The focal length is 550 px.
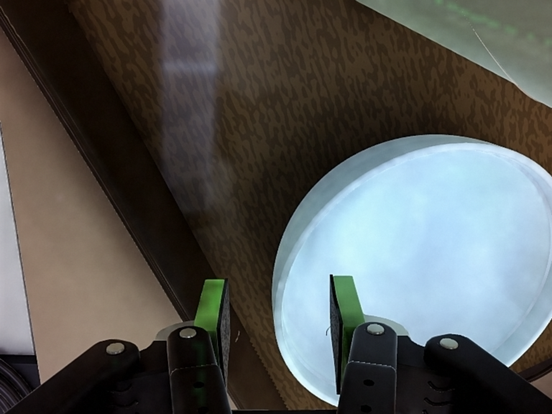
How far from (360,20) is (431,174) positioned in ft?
0.223

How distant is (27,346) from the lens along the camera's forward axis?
42.1cm

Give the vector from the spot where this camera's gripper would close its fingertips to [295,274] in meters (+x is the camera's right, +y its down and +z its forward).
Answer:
(0.006, -0.006, 0.023)

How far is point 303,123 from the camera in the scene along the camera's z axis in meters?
0.216

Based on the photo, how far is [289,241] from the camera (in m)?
0.181

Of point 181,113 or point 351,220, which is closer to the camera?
point 181,113

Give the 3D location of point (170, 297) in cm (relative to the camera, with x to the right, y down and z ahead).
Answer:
(-4.0, 3.4, 20.9)

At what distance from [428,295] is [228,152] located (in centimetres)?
11.1

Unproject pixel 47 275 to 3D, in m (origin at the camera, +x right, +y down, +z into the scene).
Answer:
(-0.094, 0.028, 0.225)

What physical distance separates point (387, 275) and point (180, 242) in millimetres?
96

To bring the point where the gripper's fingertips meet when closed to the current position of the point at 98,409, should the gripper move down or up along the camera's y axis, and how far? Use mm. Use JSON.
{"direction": "down", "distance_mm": 22}

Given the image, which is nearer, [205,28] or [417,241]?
[205,28]

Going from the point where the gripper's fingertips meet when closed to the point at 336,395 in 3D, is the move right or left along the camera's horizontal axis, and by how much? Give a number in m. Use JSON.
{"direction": "right", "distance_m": 0.022}

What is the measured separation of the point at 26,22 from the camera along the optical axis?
163mm

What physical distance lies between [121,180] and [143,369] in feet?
0.235

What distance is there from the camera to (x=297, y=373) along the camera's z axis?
198 mm

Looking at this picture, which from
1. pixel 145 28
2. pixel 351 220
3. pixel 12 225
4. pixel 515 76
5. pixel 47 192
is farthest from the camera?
pixel 12 225

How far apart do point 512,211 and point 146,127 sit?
0.146 m

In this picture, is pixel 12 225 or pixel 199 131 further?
pixel 12 225

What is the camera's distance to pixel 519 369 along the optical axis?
0.306 metres

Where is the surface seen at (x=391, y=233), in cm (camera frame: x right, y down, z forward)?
(5.1, 1.2, 24.2)

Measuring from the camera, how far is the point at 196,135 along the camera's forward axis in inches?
8.23

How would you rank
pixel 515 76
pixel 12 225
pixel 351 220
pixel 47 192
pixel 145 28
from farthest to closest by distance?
pixel 12 225 → pixel 351 220 → pixel 47 192 → pixel 145 28 → pixel 515 76

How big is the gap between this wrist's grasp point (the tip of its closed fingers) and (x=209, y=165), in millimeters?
59

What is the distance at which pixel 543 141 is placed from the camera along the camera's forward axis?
244 millimetres

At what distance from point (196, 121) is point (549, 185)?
0.127m

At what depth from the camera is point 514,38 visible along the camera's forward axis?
0.079 meters
